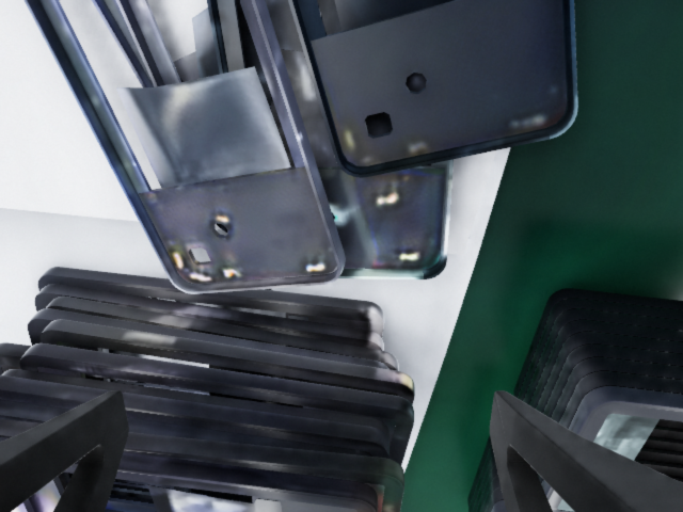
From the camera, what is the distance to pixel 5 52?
20.0 cm

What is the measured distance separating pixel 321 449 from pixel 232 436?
0.035 m

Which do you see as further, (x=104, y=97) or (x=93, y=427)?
(x=104, y=97)

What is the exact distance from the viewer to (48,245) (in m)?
0.250

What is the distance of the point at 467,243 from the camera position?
0.749 ft

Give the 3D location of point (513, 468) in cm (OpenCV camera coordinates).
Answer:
(4.2, 5.2, 13.0)

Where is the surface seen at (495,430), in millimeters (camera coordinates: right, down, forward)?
(41, 46, 141)

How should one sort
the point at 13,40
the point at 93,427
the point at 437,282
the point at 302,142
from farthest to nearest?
the point at 437,282 → the point at 13,40 → the point at 302,142 → the point at 93,427

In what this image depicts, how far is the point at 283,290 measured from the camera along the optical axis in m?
0.252

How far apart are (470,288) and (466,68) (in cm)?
11.3

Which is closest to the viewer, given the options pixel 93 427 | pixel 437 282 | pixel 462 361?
pixel 93 427

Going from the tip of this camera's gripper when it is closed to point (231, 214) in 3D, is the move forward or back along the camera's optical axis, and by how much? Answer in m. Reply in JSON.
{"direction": "forward", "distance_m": 0.057}

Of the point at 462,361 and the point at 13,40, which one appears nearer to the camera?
the point at 13,40

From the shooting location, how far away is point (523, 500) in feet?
0.410

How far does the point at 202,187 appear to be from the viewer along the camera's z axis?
0.198 meters

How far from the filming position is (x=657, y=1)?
0.176 m

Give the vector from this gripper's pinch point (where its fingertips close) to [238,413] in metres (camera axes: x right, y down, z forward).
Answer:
(-0.032, 0.020, 0.066)

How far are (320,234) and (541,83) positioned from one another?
88 mm

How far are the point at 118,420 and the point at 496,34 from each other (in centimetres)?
15.1

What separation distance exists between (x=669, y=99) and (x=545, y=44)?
2.68 inches

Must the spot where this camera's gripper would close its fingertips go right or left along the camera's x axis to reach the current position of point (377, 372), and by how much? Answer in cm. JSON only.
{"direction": "right", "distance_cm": 2.4}

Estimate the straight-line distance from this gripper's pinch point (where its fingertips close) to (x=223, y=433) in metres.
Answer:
0.079

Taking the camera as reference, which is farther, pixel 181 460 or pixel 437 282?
pixel 437 282

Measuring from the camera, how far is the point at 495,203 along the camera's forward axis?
222mm

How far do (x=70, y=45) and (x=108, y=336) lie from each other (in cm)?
11.6

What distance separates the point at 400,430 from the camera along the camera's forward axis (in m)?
0.224

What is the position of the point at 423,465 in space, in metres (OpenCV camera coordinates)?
(0.049, 0.127, 0.324)
